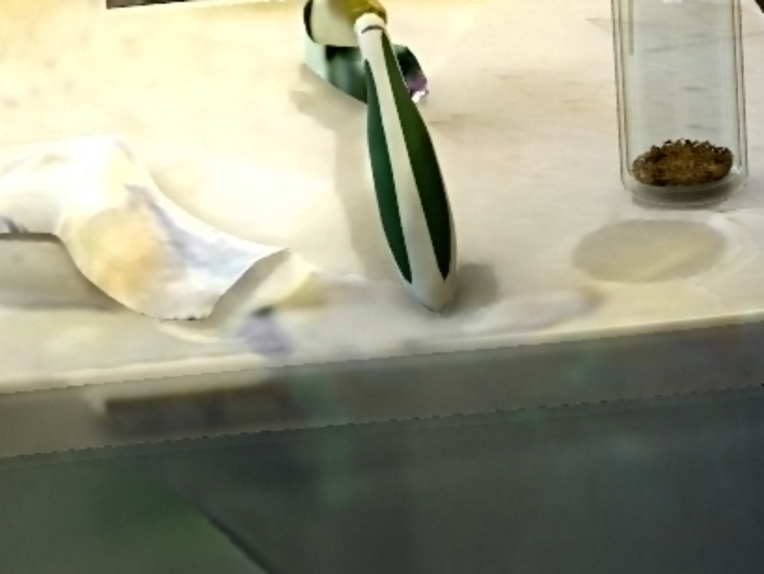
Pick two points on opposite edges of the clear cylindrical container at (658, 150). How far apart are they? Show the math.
Real span: about 4.6 cm
Opposite edges: (617, 88), (743, 82)
Span in the image = sqrt((743 - 617)^2 + (88 - 82)^2) = 126 px
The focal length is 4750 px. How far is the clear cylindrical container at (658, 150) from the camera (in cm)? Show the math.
Depth = focal length * real span / span in the image = 4750 * 4.6 / 126 = 173.4 cm
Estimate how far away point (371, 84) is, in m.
1.78
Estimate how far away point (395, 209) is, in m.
1.71
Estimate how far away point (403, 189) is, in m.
1.72
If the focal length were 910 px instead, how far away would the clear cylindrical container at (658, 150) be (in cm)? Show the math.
Depth = focal length * real span / span in the image = 910 * 4.6 / 126 = 33.2 cm
